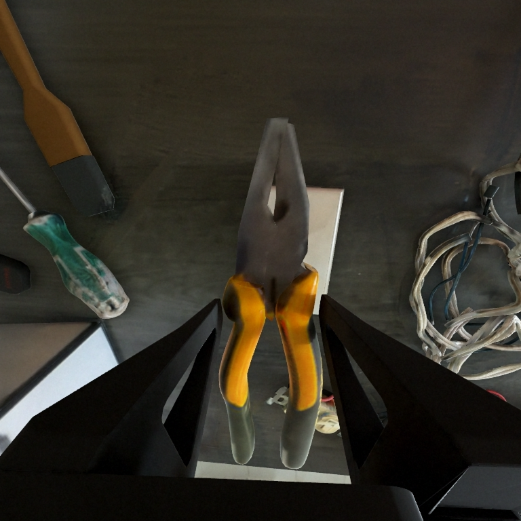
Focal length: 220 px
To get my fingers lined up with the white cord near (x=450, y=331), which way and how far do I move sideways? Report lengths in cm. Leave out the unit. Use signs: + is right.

17.5

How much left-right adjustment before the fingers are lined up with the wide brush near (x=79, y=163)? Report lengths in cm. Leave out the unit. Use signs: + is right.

-15.7

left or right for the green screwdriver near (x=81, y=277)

left

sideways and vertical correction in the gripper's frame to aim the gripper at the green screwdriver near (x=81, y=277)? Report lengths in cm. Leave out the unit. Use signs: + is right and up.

-16.9, -3.4

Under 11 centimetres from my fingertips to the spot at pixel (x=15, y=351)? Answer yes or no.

No.

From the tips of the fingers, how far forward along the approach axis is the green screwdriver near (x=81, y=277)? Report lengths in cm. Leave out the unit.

6.9

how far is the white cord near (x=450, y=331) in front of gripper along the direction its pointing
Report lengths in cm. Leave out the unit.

6.4

